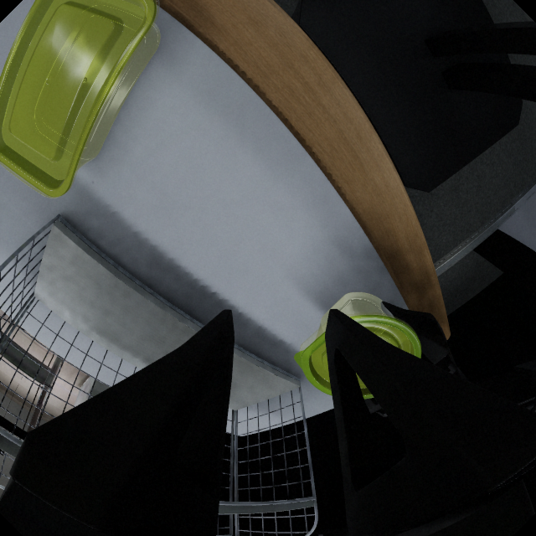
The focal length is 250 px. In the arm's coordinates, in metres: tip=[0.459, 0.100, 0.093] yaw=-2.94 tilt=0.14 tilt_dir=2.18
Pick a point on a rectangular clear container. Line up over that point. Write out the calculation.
Rectangular clear container: at (90, 145)
Going straight down, the gripper lands at: (264, 198)
Gap right in the image ≈ -0.127 m
Gap up in the image ≈ 0.064 m
Image right, in the arm's axes = (cos(yaw), sin(yaw)) = (cos(-2.94), sin(-2.94)) = (-0.980, -0.200)
Image up, in the arm's axes = (-sin(yaw), cos(yaw)) = (0.200, -0.980)
Move = gap right × image right + gap up × image up = -0.127 × (-0.980, -0.200) + 0.064 × (0.200, -0.980) = (0.137, -0.037) m
Goal = tip + move = (0.459, 0.100) + (0.137, -0.037) = (0.596, 0.063) m
Length of the move = √(0.137² + (-0.037)²) = 0.142 m
Lined up before the move (within 0.02 m)? 0.142 ≥ 0.02, so no
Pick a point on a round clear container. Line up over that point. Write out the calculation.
Round clear container: at (358, 300)
Going straight down, the gripper lands at: (264, 198)
Gap right in the image ≈ 0.082 m
Gap up in the image ≈ -0.078 m
Image right, in the arm's axes = (cos(yaw), sin(yaw)) = (cos(-2.94), sin(-2.94)) = (-0.980, -0.200)
Image up, in the arm's axes = (-sin(yaw), cos(yaw)) = (0.200, -0.980)
Move = gap right × image right + gap up × image up = 0.082 × (-0.980, -0.200) + (-0.078) × (0.200, -0.980) = (-0.096, 0.060) m
Goal = tip + move = (0.459, 0.100) + (-0.096, 0.060) = (0.363, 0.160) m
Length of the move = √((-0.096)² + 0.060²) = 0.113 m
Lined up before the move (within 0.02 m)? 0.113 ≥ 0.02, so no
